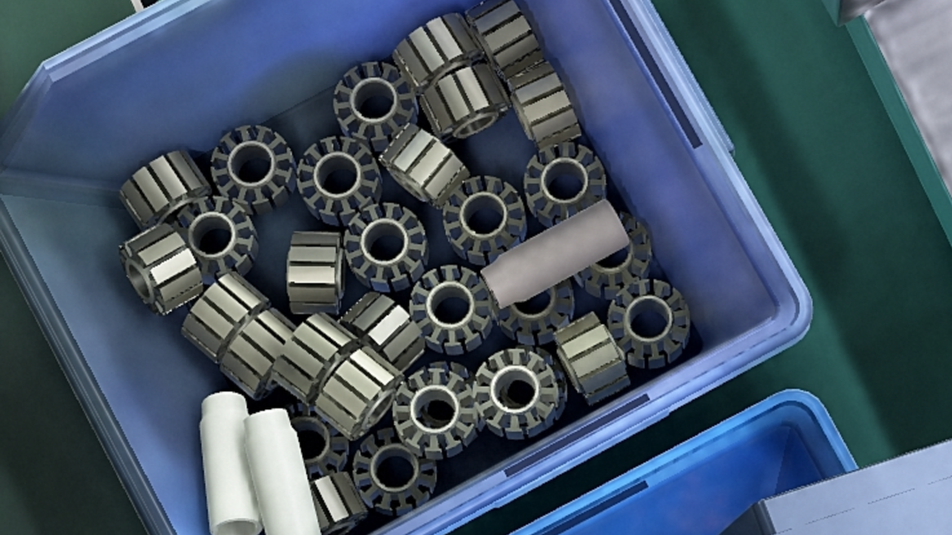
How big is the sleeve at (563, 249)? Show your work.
Actual size ≈ 3.1 cm
Opposite edges: (489, 290), (619, 220)
Apparent size = √((619 - 489)² + (290 - 220)²) = 148 px
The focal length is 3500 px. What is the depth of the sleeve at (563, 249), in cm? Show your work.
Depth = focal length · actual size / apparent size = 3500 · 3.1 / 148 = 73.3 cm
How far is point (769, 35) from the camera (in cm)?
76.7
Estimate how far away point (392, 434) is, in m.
0.74
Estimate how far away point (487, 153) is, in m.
0.76
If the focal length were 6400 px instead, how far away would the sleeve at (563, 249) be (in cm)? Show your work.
Depth = focal length · actual size / apparent size = 6400 · 3.1 / 148 = 134.1 cm
